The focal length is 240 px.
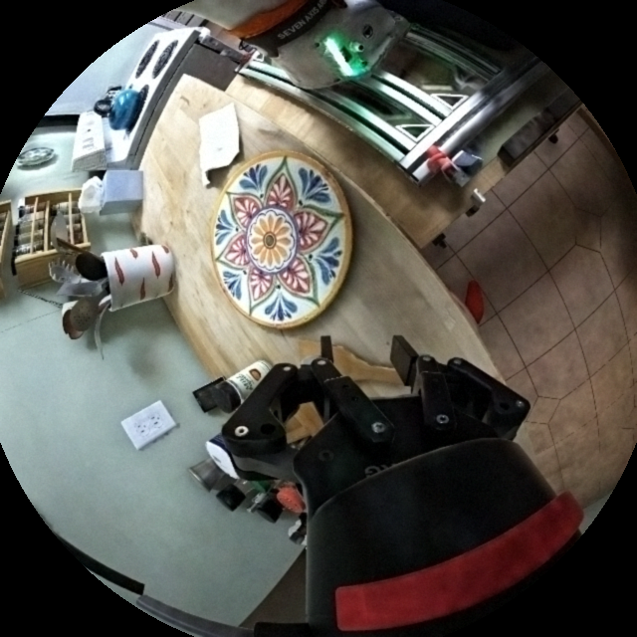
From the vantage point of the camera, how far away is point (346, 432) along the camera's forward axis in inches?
3.13

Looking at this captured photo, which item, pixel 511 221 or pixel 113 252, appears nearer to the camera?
pixel 113 252

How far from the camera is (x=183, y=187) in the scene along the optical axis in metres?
0.412

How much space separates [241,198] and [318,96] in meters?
0.220

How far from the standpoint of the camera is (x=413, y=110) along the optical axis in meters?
0.210

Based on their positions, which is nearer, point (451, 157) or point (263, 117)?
point (451, 157)

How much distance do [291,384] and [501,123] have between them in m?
0.408

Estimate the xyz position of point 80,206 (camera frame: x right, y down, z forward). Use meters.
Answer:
(-0.714, -0.335, 0.383)

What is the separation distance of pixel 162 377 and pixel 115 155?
0.941 meters

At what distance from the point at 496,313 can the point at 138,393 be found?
1.388 metres

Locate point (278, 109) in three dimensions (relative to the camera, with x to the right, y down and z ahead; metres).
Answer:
(-0.078, -0.402, 0.324)

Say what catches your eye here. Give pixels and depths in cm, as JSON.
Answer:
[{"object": "black spoon", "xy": [89, 266], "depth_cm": 28.6}, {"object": "white container", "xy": [152, 266], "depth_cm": 43.5}, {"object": "blue tissue box", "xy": [98, 195], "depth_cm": 40.8}, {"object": "colourful patterned plate", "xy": [293, 237], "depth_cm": 31.1}]

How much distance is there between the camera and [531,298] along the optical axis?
2.645ft

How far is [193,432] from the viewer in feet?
1.435

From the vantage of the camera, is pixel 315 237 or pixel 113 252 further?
pixel 113 252

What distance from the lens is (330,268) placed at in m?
0.286

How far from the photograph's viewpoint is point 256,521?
383 millimetres

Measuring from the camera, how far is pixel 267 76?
0.272m
